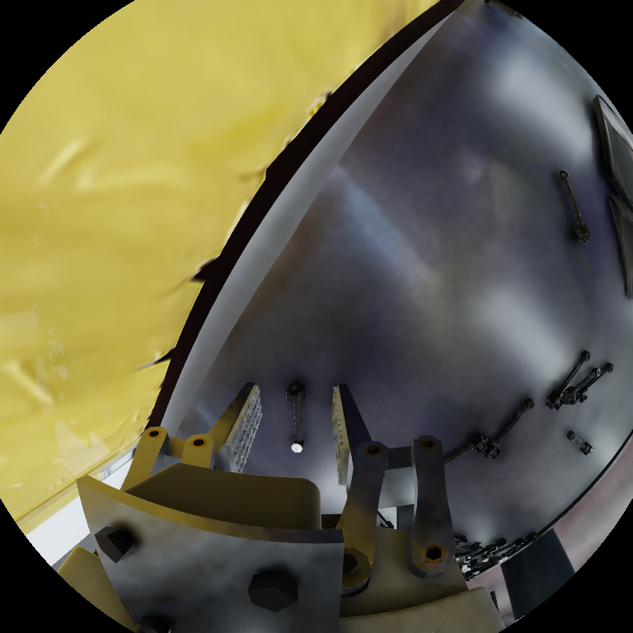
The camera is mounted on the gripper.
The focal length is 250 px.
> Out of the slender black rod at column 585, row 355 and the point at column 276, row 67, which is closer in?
Looking at the slender black rod at column 585, row 355 and the point at column 276, row 67, the camera sits closer to the point at column 276, row 67.
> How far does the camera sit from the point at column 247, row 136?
Judging by eye, the point at column 247, row 136 is 0.11 metres from the camera.
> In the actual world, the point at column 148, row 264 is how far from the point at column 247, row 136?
As the crow flies, the point at column 148, row 264 to the point at column 247, row 136 is 0.09 metres.
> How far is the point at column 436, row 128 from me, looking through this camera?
In this image, the depth of the point at column 436, row 128 is roughly 0.11 metres.
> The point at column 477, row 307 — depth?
Judging by eye, the point at column 477, row 307 is 0.12 metres from the camera.
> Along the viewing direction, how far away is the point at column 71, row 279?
The estimated depth of the point at column 71, row 279 from the camera is 0.07 metres.
